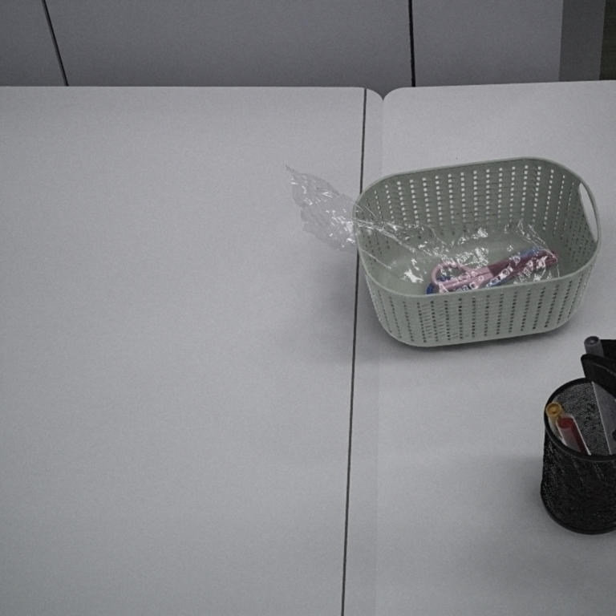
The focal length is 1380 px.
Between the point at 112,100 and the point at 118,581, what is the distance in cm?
65.1

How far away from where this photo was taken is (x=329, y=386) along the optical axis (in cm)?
129.2

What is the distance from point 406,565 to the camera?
3.788 feet

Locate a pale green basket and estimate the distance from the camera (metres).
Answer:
(549, 309), 1.262 metres

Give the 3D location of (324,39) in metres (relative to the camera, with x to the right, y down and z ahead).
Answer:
(0.019, -0.305, 1.576)

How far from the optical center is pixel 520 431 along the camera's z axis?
1.237 m

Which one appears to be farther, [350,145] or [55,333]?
[350,145]

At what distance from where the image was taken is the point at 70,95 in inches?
64.00

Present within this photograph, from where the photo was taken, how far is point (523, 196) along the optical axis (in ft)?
4.460

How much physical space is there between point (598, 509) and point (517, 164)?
369mm

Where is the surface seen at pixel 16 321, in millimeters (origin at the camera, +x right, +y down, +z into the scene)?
(-292, 13, 1385)

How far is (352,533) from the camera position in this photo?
118.0 centimetres

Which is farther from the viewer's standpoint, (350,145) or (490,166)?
(350,145)

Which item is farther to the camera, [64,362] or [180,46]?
[180,46]

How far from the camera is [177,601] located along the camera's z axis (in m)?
1.150

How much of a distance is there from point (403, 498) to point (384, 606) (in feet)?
0.352

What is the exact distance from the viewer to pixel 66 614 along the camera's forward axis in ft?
3.779

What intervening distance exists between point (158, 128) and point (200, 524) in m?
0.542
